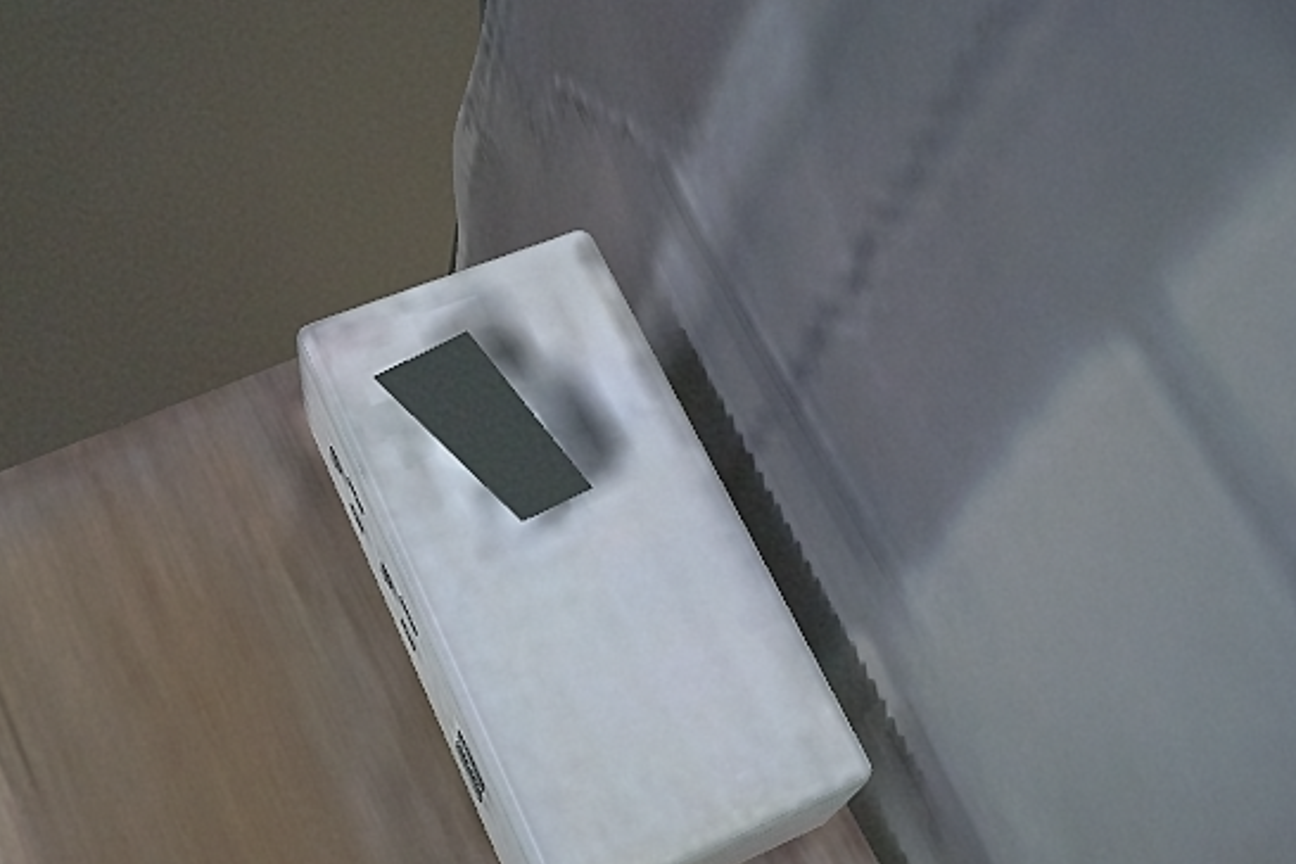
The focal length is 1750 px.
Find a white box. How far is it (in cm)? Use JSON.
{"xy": [478, 447], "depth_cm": 37.0}
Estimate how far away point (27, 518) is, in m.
0.41
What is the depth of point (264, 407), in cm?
42.3
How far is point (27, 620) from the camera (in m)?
0.40
